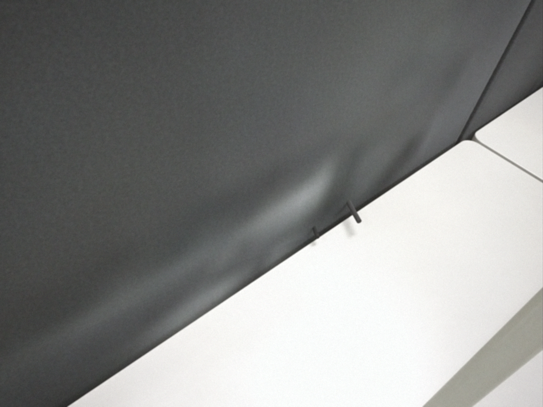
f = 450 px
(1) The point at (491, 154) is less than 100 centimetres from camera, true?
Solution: Yes
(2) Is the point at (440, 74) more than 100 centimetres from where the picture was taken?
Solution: No
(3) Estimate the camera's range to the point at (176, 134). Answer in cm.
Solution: 28.0
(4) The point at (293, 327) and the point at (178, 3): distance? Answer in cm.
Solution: 32.8
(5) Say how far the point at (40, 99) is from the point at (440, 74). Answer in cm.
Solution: 43.2
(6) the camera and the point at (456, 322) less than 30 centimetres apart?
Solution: No
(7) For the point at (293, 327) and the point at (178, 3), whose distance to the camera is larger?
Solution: point at (293, 327)
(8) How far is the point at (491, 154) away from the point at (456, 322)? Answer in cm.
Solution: 32.4
